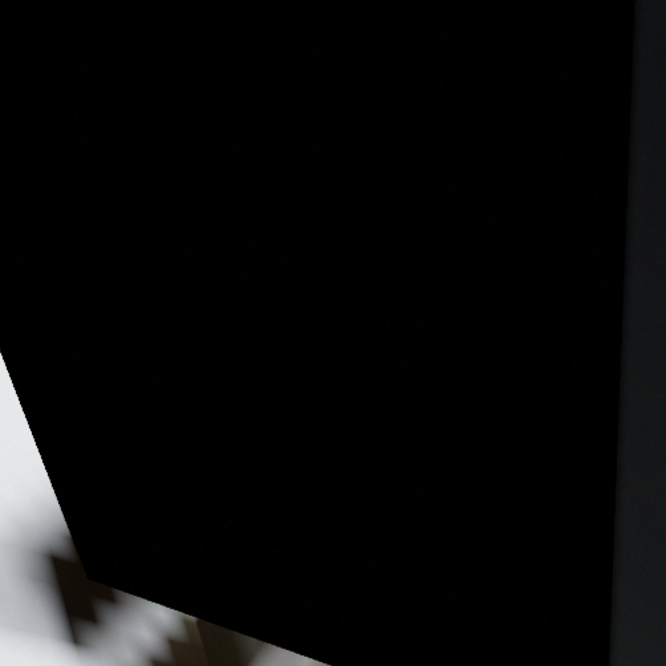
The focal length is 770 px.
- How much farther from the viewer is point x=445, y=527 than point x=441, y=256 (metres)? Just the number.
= 0.34
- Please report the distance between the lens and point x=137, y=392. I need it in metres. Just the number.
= 2.45
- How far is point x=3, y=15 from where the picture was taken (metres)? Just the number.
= 2.05
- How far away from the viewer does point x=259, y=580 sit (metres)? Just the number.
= 2.57
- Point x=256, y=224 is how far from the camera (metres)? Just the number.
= 1.91
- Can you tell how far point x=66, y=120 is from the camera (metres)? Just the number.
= 2.09
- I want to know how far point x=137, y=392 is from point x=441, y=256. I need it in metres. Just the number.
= 1.20
